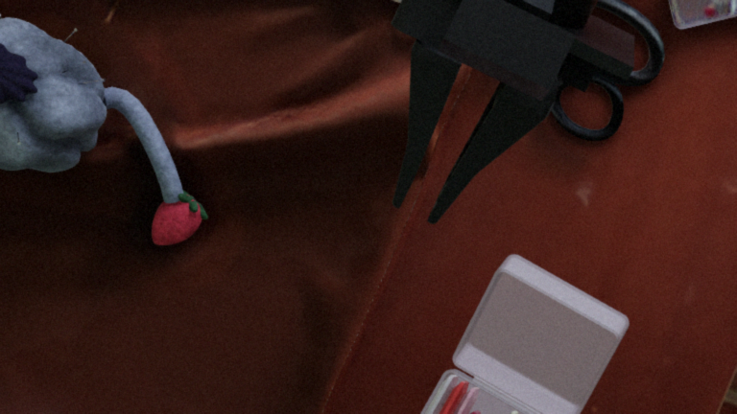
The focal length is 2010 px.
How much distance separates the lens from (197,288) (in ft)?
3.38

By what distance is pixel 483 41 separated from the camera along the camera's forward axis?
714mm

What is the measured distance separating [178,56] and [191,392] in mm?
173

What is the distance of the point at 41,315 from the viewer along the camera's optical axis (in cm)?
103.7

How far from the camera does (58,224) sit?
3.413ft

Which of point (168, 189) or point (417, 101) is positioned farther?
point (168, 189)

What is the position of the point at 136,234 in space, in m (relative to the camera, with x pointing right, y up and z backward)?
(-0.119, -0.014, -1.035)

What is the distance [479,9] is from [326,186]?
318 mm

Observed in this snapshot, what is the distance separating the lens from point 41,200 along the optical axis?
41.03 inches

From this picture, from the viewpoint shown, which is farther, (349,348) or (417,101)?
(349,348)

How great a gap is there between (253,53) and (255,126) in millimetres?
42

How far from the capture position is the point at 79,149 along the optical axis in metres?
1.01

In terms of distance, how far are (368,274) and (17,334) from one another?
0.611 feet

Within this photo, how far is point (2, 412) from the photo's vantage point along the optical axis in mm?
1026

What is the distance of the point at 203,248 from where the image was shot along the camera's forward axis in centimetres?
102.9

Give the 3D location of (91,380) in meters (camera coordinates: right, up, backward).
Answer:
(-0.142, -0.090, -1.033)
